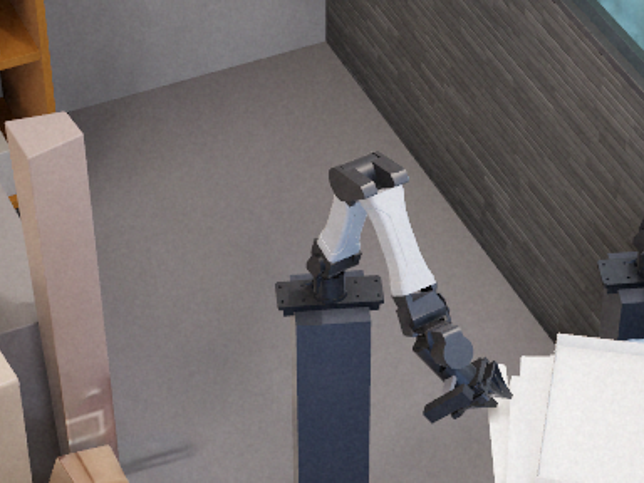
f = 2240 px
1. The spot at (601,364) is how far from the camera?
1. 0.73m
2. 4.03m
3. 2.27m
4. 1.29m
2. 4.03m
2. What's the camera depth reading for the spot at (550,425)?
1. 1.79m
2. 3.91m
2. 3.91m
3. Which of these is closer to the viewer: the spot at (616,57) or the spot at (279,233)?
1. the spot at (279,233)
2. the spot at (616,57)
2. the spot at (616,57)
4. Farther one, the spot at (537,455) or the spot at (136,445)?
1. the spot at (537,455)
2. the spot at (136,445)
2. the spot at (136,445)
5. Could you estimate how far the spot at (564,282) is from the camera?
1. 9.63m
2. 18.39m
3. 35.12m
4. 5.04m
4. 5.04m
